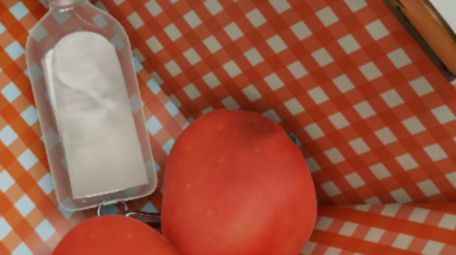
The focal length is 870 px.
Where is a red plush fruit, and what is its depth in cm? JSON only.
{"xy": [244, 203], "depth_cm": 25.0}
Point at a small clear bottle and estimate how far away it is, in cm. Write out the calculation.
Position in the image: (90, 81)
Edges: (40, 123), (141, 103)
Size in pixels = √((141 - 40)² + (123 - 103)²) = 103 px
True size ≈ 3.4 cm
Depth = focal length × true size / size in pixels = 870 × 3.4 / 103 = 28.7 cm
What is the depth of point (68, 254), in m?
0.252
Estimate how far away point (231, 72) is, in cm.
28.9
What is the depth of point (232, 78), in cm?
29.0
